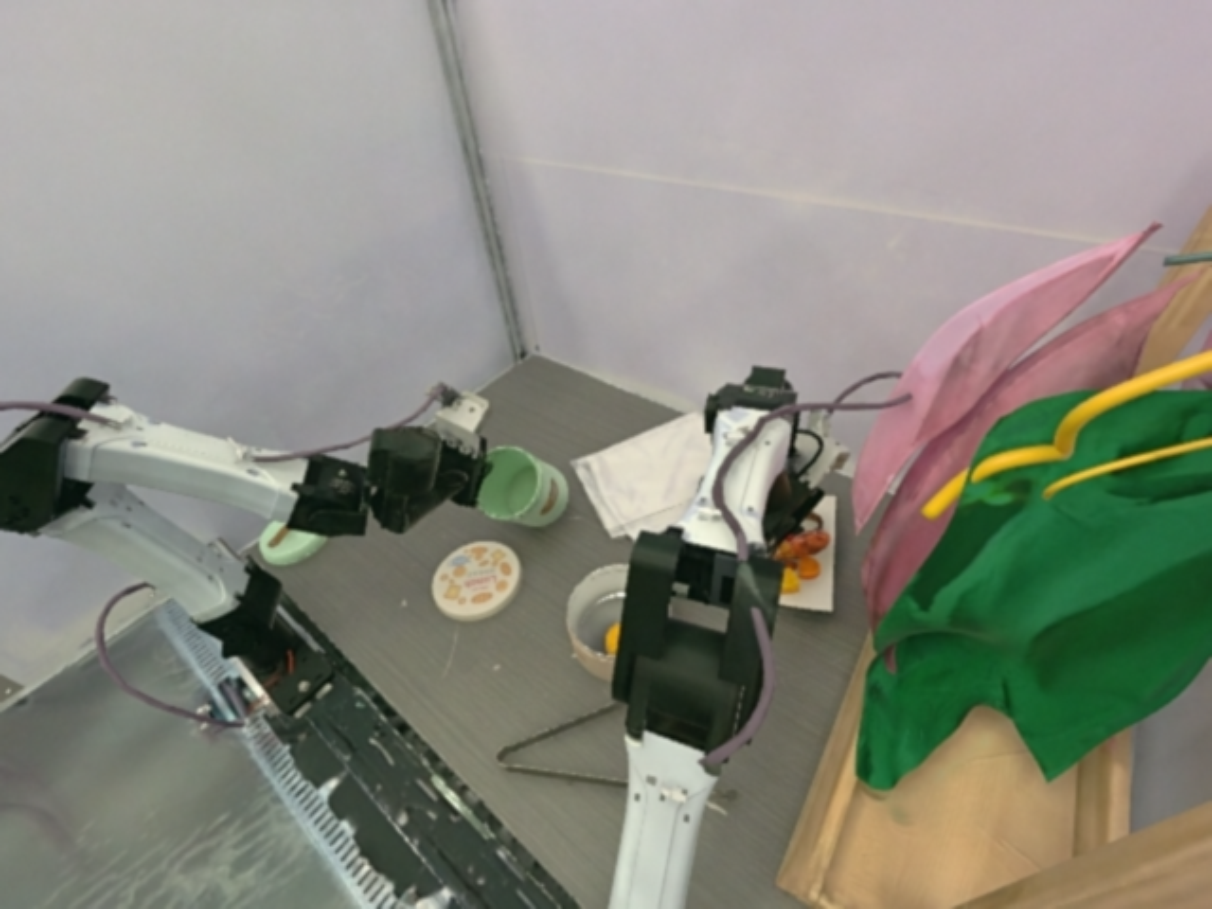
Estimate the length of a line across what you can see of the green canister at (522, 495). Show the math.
Real span ≈ 9.6 cm
Opposite edges: (517, 522), (532, 455)
Apparent span = sqrt((532 - 517)^2 + (522 - 455)^2) = 69 px
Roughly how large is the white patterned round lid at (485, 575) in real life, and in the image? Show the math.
Real span ≈ 13.4 cm
Opposite edges: (435, 601), (518, 560)
Apparent span = sqrt((518 - 435)^2 + (601 - 560)^2) = 93 px
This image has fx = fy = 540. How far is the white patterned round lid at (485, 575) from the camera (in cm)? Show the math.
Distance from the camera = focal length * real span / apparent span = 540 * 13.4 / 93 = 77.8 cm
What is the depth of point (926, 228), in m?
0.661
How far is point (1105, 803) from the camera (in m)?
0.528
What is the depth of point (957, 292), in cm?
68.1
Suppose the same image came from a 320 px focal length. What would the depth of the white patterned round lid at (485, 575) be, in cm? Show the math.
Distance from the camera = focal length * real span / apparent span = 320 * 13.4 / 93 = 46.1 cm
